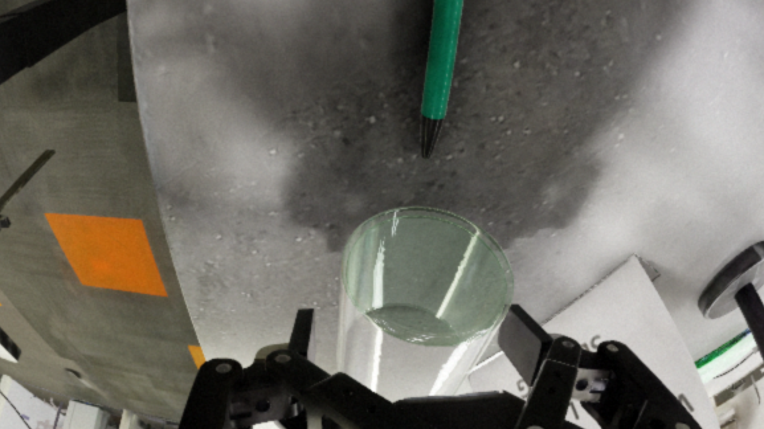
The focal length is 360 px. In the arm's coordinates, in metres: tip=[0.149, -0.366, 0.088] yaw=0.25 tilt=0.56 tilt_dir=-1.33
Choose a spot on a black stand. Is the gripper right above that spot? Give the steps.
Black stand: at (739, 273)
Where the gripper would land: (398, 248)
Gap right in the image ≈ 0.354 m
Gap up in the image ≈ -0.011 m
Image right, in the arm's axes = (cos(yaw), sin(yaw)) = (cos(0.25), sin(0.25)) = (0.969, 0.247)
Image up, in the arm's axes = (-sin(yaw), cos(yaw)) = (-0.247, 0.969)
Move = gap right × image right + gap up × image up = 0.354 × (0.969, 0.247) + (-0.011) × (-0.247, 0.969) = (0.346, 0.077) m
Target = tip + move = (0.149, -0.366) + (0.346, 0.077) = (0.495, -0.289) m
Length of the move = √(0.346² + 0.077²) = 0.354 m
Lined up (within 0.02 m)? 0.354 ≥ 0.02, so no
